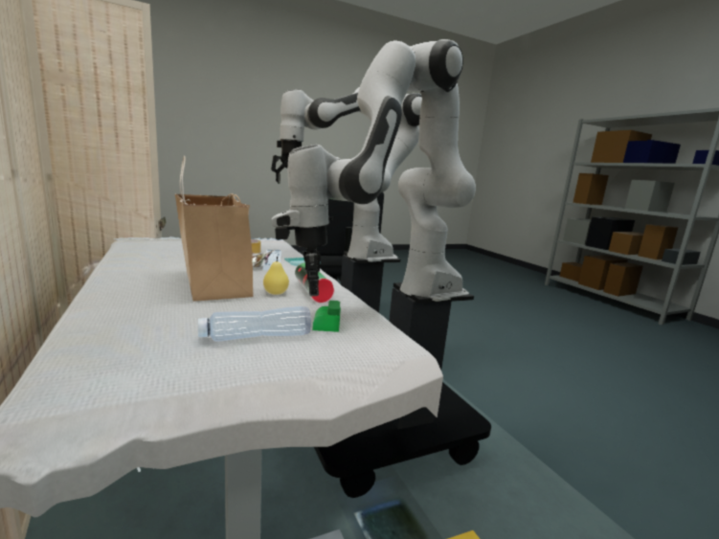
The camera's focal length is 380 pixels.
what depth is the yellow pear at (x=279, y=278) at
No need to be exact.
109 centimetres
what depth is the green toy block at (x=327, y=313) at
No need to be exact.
89 centimetres
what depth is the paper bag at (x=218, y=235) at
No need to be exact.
99 centimetres
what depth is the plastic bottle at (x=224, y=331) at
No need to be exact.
78 centimetres
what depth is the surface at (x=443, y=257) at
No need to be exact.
119 centimetres
